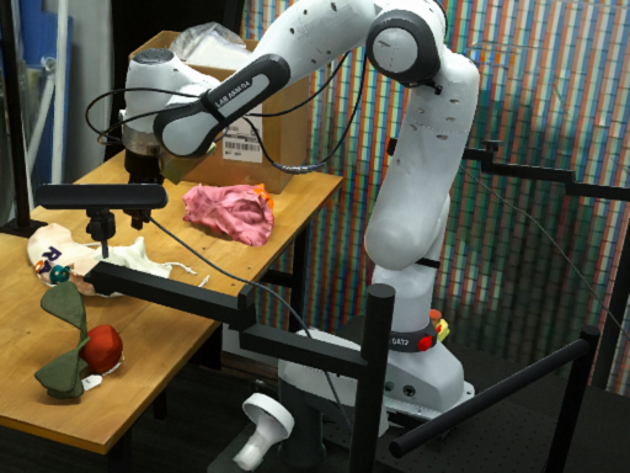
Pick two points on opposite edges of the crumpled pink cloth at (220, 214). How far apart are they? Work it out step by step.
Actual size ≈ 20.3 cm
Opposite edges: (184, 214), (272, 214)
Size in pixels = 272 − 184 = 88 px
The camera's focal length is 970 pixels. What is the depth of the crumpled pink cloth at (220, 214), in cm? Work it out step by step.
Distance = focal length × actual size / size in pixels = 970 × 20.3 / 88 = 223.8 cm
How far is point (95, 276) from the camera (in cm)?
132.2
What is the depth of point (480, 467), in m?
1.695
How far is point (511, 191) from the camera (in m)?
2.649
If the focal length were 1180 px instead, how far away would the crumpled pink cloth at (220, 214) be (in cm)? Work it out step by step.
Distance = focal length × actual size / size in pixels = 1180 × 20.3 / 88 = 272.2 cm
